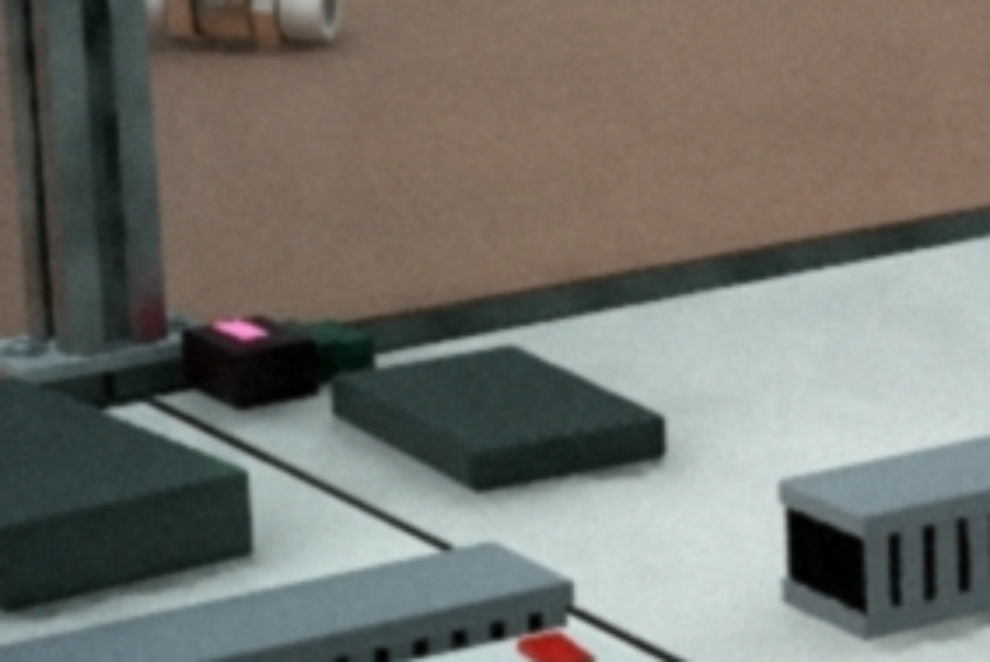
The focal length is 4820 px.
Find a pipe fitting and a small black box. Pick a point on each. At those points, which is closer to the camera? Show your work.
Pipe fitting: at (246, 8), depth: about 232.9 cm
Small black box: at (229, 362), depth: about 173.4 cm
Comparison: 173.4 < 232.9
Closer: small black box
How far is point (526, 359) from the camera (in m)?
1.74
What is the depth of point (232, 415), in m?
1.74
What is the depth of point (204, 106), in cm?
220.7
